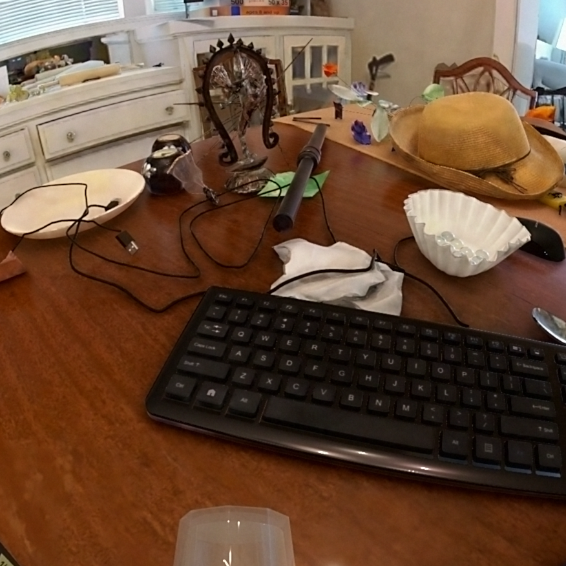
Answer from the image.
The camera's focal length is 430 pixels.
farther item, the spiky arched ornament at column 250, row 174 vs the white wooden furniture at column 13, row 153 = The white wooden furniture
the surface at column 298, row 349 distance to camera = 31.1 cm
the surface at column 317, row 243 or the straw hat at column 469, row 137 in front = The surface at column 317, row 243
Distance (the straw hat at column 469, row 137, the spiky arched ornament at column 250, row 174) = 35.1 cm
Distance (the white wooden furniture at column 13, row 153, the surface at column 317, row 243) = 150.1 cm
